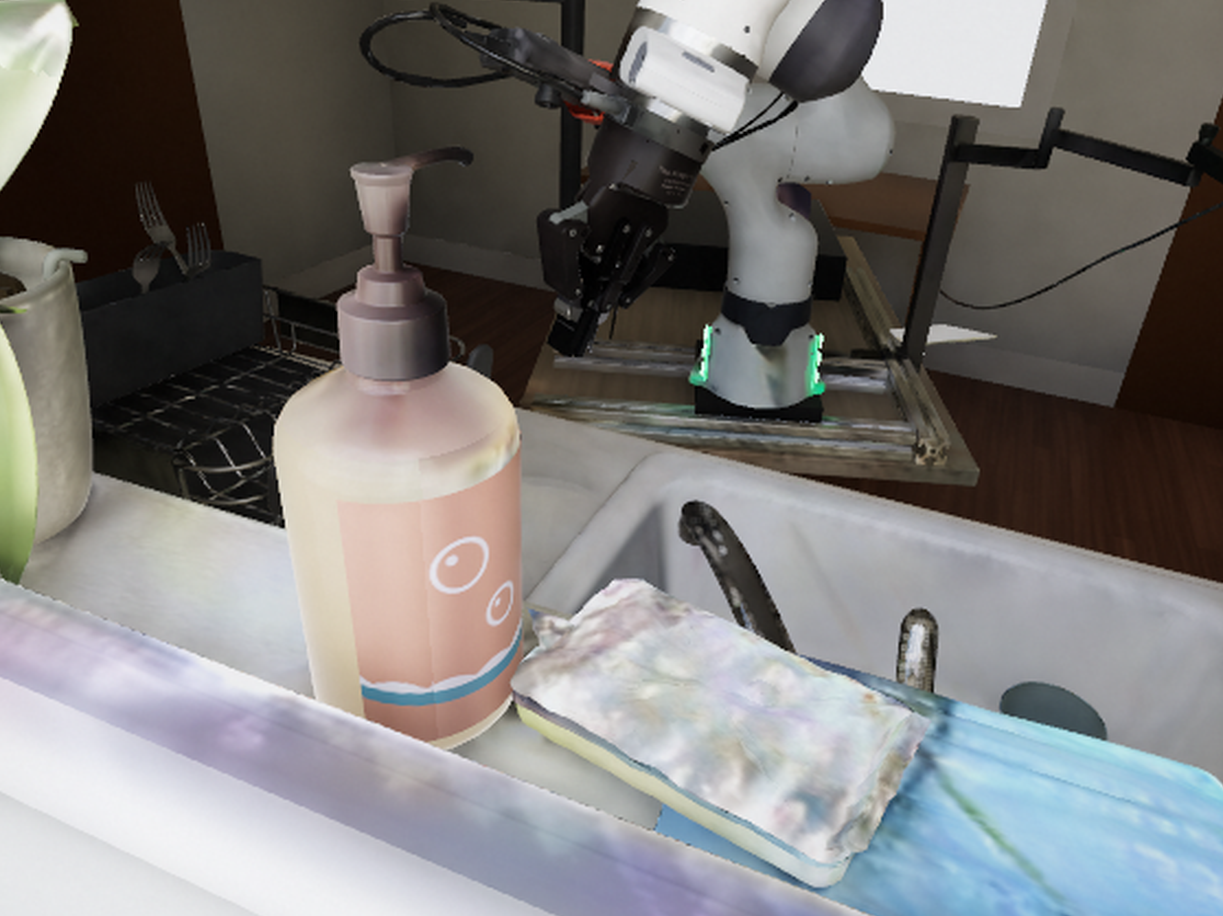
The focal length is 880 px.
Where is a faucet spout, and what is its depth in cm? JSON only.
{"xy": [704, 520], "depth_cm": 58.7}
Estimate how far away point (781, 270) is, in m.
1.076
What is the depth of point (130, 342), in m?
0.885
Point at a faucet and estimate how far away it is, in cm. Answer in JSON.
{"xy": [921, 623], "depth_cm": 45.9}
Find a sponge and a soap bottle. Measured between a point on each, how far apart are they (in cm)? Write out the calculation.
Sponge: at (619, 673), depth ≈ 28.0 cm
Soap bottle: at (443, 483), depth ≈ 22.5 cm
Offset across the image ≈ 7.6 cm
Depth offset = 28.0 - 22.5 = 5.5 cm
Distance = √(offset across the image² + depth offset²) = √(7.6² + 5.5²) = 9.4 cm
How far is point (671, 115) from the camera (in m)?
0.553
